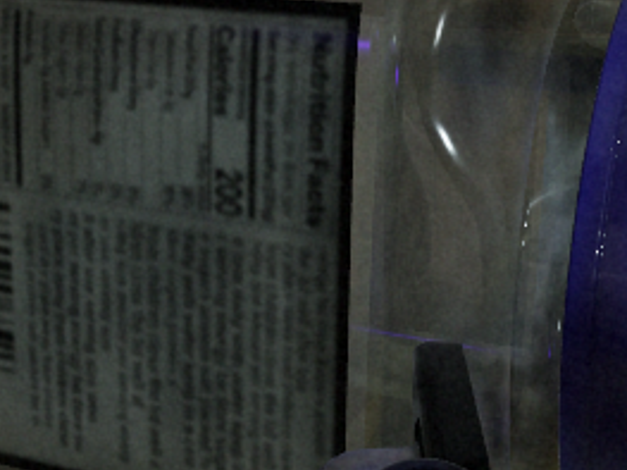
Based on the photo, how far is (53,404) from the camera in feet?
0.734

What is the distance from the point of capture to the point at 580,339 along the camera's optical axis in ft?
0.584

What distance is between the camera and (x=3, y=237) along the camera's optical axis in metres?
0.220

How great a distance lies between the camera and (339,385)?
197 millimetres

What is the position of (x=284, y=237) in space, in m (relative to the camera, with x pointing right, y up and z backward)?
(-0.005, 0.000, -0.195)

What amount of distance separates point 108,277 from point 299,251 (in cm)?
3.8

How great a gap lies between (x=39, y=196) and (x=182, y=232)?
0.097ft

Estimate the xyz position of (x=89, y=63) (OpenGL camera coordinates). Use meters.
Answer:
(-0.038, 0.029, -0.204)

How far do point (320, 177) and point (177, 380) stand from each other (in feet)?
0.155

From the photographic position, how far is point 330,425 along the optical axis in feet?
0.655

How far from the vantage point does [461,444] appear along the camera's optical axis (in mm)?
133

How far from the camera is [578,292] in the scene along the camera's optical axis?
0.581ft

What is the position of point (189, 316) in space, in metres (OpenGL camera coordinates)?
(-0.021, -0.014, -0.207)

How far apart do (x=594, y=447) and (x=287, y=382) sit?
0.052m

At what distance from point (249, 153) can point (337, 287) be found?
2.6 centimetres

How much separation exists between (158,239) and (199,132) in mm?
21

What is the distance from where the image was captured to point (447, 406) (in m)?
0.142

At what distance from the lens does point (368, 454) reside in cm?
13.8
